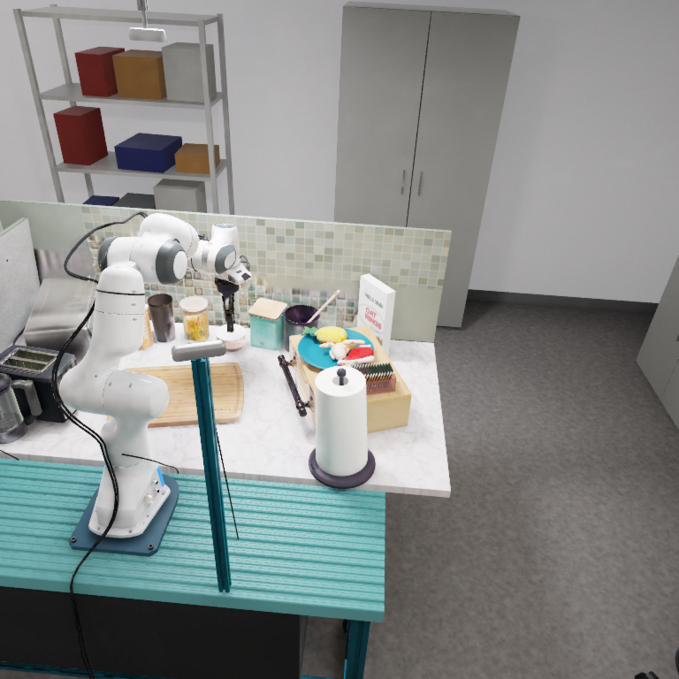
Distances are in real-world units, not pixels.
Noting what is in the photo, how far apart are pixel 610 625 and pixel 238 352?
5.829ft

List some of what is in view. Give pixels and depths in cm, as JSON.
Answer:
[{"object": "dark cup", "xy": [165, 316], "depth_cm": 210.1}, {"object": "paper towel roll", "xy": [337, 442], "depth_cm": 156.4}, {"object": "cream plush toy", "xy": [335, 353], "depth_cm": 187.1}, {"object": "teal canister", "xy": [267, 331], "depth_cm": 211.4}, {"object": "paper towel holder", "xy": [315, 468], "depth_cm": 164.8}]

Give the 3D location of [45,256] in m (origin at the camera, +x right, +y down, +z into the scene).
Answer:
(-1.116, -0.314, 2.177)

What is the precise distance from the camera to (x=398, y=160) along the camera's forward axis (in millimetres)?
3318

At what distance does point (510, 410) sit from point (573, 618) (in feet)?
4.063

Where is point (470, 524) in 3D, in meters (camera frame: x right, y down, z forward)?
(0.592, 0.836, 2.587)

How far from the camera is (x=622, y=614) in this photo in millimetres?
2258

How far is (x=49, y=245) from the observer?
2.148 metres

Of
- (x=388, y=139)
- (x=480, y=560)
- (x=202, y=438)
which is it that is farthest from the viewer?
(x=388, y=139)

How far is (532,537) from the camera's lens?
2545 millimetres

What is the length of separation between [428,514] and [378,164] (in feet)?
6.442

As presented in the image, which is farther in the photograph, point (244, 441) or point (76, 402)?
point (244, 441)

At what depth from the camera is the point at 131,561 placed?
1403 millimetres

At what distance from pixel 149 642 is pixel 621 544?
6.694ft

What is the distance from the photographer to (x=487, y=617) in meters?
2.221

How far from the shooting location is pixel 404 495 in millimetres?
2711

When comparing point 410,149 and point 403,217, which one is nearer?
point 410,149

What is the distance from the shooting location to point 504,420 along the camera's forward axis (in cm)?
319.3
